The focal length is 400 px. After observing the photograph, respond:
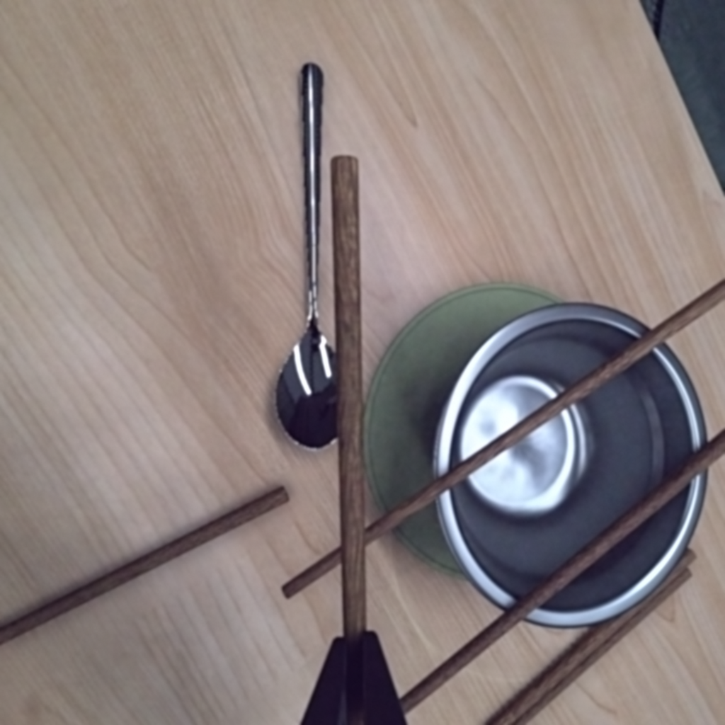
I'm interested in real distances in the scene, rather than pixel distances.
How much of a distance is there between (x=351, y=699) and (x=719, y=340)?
0.30m

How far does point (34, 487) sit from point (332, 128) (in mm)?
214

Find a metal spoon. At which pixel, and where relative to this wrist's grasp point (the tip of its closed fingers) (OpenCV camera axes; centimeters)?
[299,410], offset (-2.7, -5.4, 8.2)

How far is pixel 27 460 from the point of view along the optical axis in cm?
16.9

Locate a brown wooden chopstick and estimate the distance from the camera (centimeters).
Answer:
(605,372), 16.6 centimeters

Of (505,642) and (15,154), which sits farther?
(505,642)

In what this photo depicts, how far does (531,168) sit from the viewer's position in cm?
22.9

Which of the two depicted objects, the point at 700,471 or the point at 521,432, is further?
the point at 700,471

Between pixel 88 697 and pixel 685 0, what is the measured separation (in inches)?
70.32

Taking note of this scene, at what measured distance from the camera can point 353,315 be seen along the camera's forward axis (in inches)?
3.99

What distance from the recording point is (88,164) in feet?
0.58

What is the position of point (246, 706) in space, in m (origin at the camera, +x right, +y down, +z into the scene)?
(-0.054, 0.161, 0.188)

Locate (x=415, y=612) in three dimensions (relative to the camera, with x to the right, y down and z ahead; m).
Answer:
(0.028, 0.130, 0.208)

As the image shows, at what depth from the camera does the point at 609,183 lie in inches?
9.49

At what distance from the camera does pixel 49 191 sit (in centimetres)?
17.3

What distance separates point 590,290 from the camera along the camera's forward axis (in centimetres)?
23.7

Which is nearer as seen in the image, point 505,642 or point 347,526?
point 347,526

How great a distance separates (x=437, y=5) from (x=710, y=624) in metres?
0.40

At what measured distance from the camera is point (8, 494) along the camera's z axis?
0.549ft
